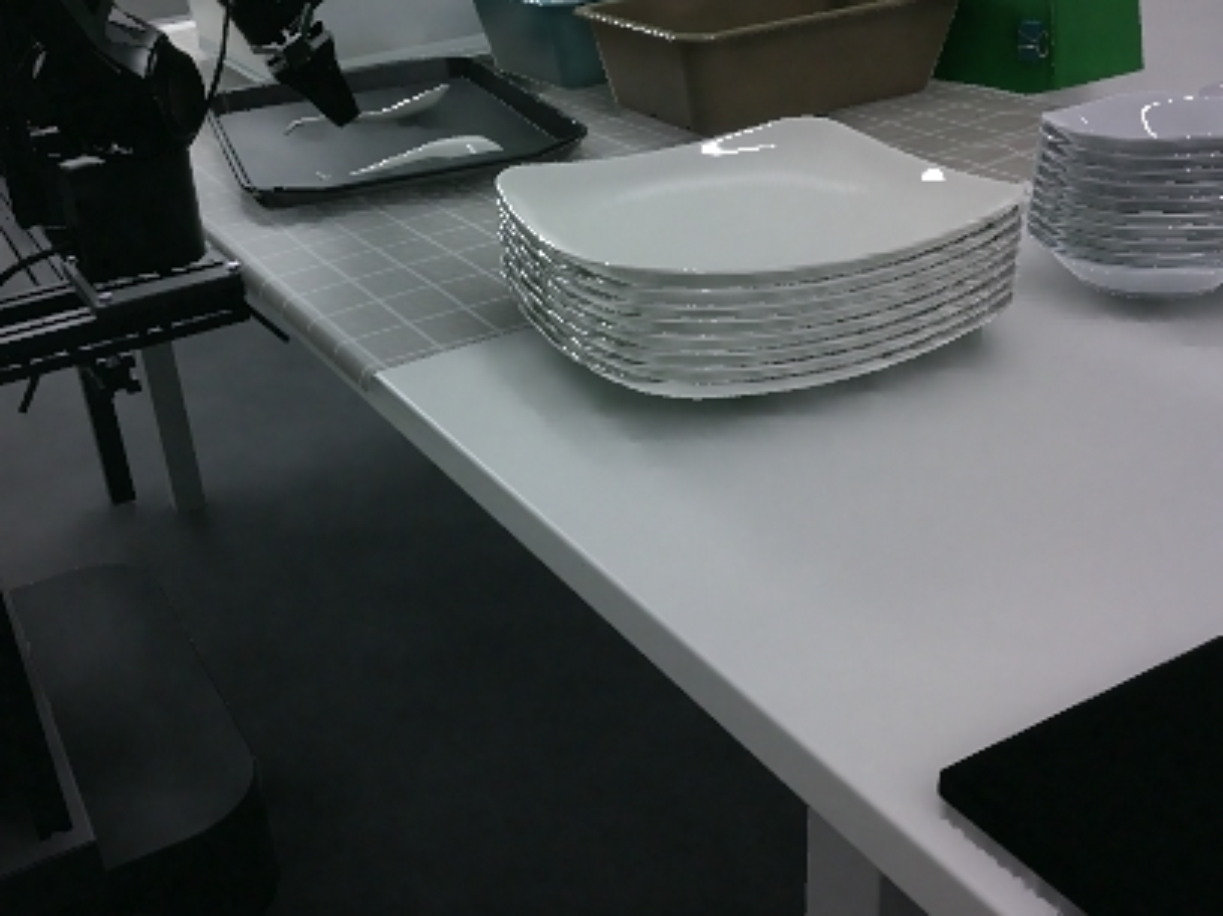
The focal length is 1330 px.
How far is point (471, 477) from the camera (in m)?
0.659
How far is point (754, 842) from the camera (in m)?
1.414
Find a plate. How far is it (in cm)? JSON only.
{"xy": [784, 323], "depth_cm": 63.5}
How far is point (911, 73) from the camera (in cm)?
115.9
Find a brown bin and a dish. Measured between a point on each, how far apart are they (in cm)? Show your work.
Brown bin: pixel (670, 43), depth ≈ 108.9 cm
Dish: pixel (1134, 218), depth ≈ 69.7 cm
Difference across the image ≈ 27.3 cm
Depth difference = 108.9 − 69.7 = 39.2 cm
Distance = √(difference across the image² + depth difference²) = √(27.3² + 39.2²) = 47.8 cm
